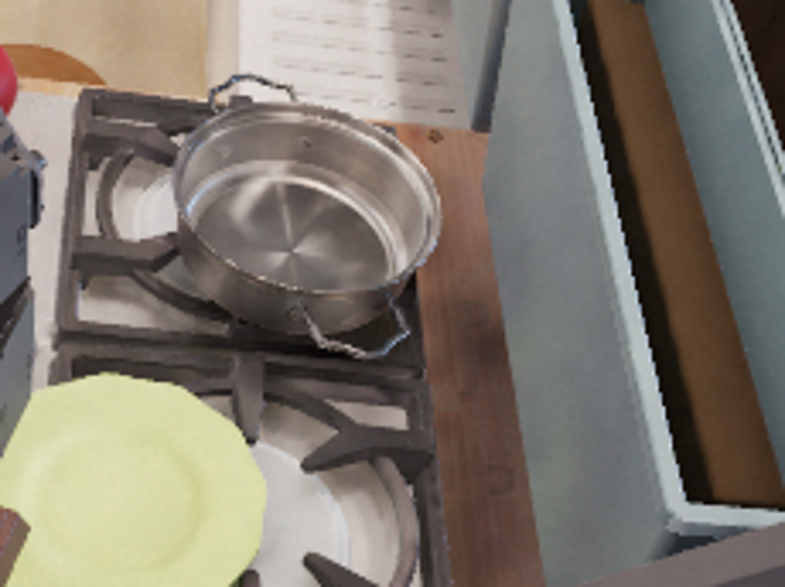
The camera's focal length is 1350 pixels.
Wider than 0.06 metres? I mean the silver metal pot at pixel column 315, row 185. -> yes
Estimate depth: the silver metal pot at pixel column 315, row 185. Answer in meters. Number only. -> 0.531
